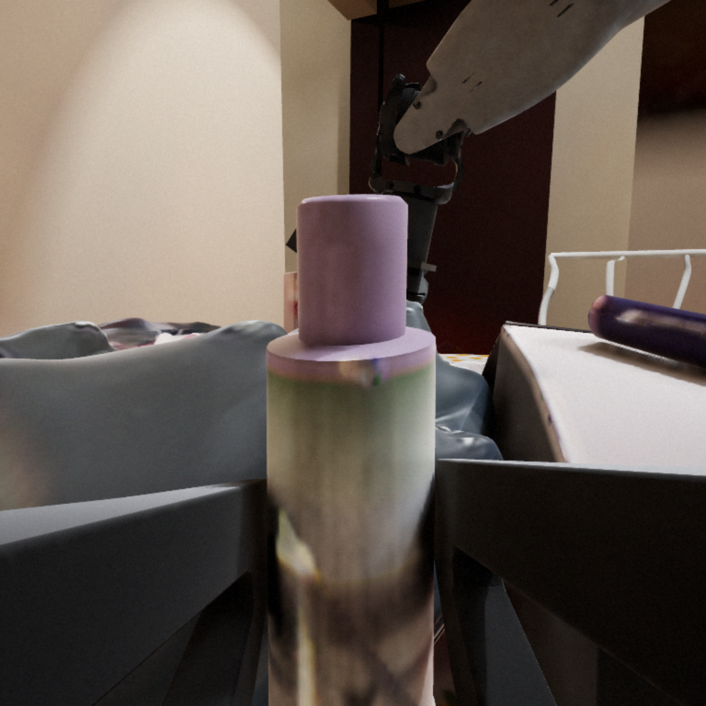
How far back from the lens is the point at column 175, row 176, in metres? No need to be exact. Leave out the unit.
1.33
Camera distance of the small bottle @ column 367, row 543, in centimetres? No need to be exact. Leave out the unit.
6
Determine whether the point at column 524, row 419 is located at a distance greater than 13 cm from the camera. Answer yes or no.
Yes.
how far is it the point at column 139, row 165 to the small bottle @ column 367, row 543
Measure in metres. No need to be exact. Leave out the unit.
1.34
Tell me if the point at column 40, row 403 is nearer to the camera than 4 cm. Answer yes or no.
No.
